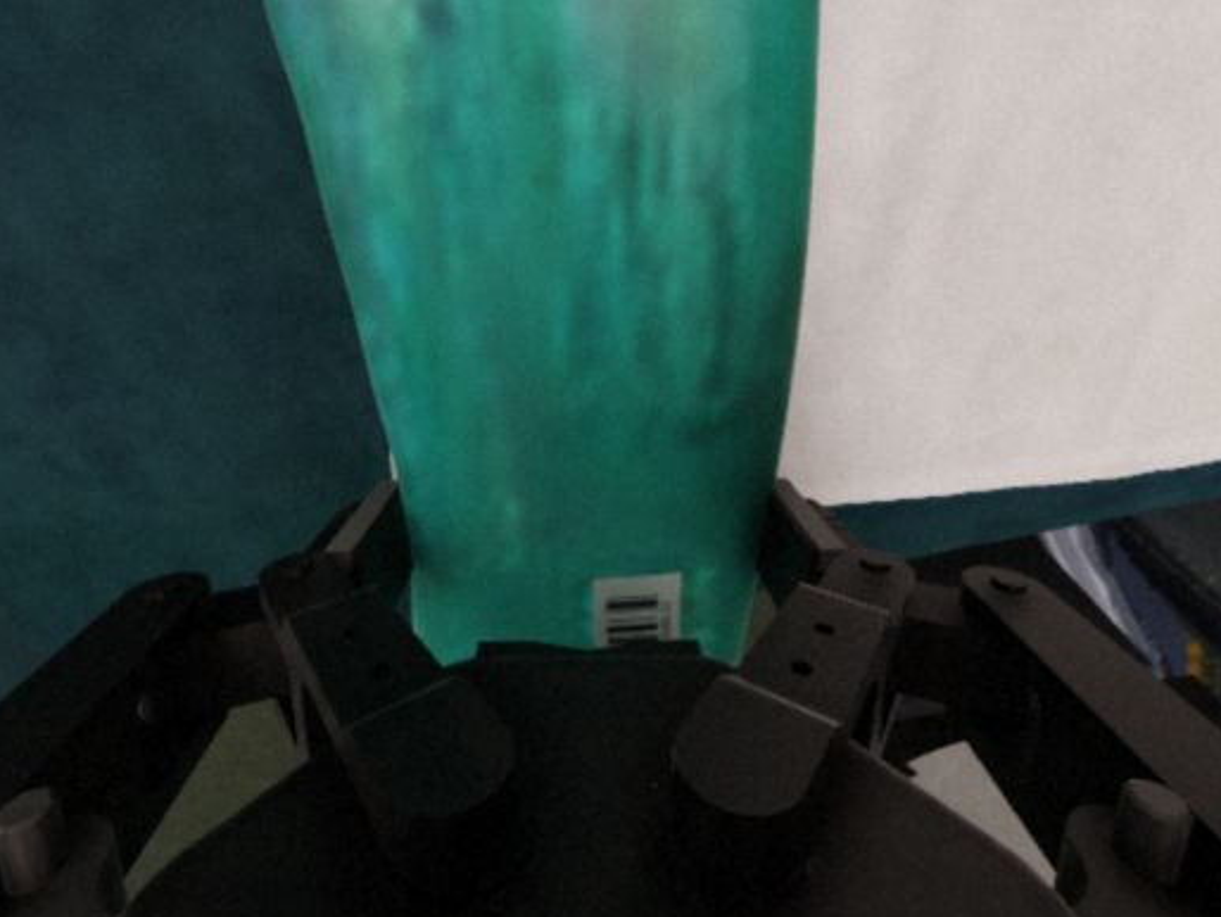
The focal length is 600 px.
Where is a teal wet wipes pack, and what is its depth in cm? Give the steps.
Location: (625, 305)
Endpoints: (328, 223), (812, 203)
Size in the image = √((812 - 328)² + (223 - 203)²) = 484 px
Real size ≈ 8.5 cm
Distance from the camera = focal length · real size / size in the image = 600 · 8.5 / 484 = 10.5 cm
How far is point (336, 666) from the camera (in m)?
0.070
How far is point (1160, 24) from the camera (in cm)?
15.1
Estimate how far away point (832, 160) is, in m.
0.167
